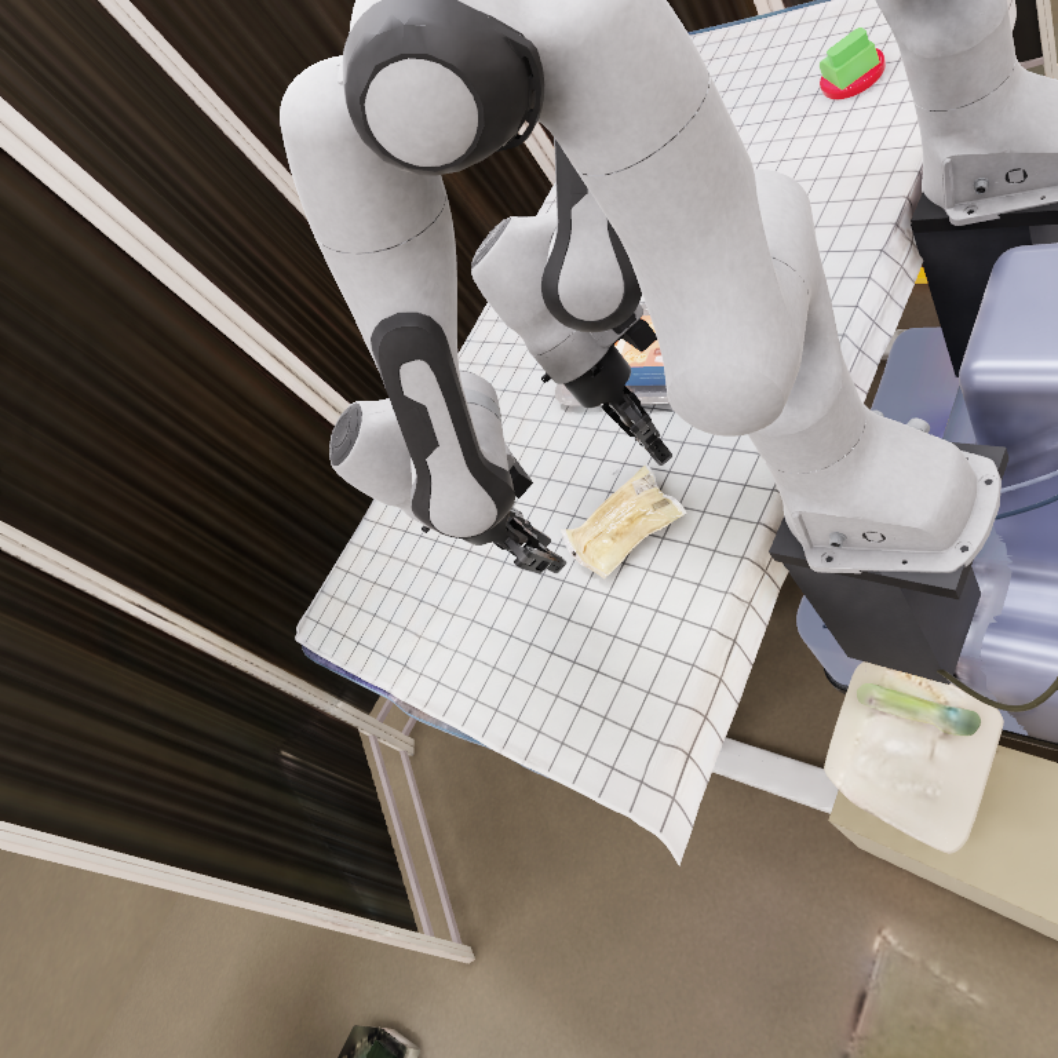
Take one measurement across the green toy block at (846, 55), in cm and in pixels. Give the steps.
True size ~ 6.2 cm
Edge pixels: (836, 42), (861, 75)
Size in the image = sqrt((861 - 836)**2 + (75 - 42)**2) = 41 px
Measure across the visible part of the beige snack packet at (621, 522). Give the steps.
True size ~ 14.4 cm
Edge pixels: (576, 559), (661, 491)
Size in the image = sqrt((661 - 576)**2 + (559 - 491)**2) = 109 px
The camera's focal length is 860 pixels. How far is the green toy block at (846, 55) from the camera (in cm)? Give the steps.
Depth = focal length * true size / size in the image = 860 * 6.2 / 41 = 130.0 cm
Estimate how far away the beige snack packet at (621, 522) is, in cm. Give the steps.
Depth = focal length * true size / size in the image = 860 * 14.4 / 109 = 113.6 cm
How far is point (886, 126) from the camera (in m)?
1.261
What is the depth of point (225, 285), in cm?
160.6
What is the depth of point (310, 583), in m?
1.836
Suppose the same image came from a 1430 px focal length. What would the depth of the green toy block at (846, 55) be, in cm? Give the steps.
Depth = focal length * true size / size in the image = 1430 * 6.2 / 41 = 216.2 cm
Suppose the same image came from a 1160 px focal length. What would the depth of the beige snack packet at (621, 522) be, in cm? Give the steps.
Depth = focal length * true size / size in the image = 1160 * 14.4 / 109 = 153.2 cm
